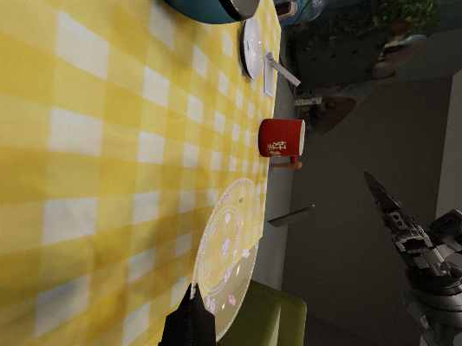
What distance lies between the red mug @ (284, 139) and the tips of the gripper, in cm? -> 34.5 cm
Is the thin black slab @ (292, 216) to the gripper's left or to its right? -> right
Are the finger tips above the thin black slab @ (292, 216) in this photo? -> no
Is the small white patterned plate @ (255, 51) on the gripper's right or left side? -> right
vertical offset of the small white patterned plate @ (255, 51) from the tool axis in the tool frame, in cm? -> up: 26.5 cm
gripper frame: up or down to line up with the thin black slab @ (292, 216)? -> down
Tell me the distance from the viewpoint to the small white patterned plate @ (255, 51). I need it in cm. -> 35.5 cm
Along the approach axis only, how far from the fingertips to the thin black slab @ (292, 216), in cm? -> 23.5 cm
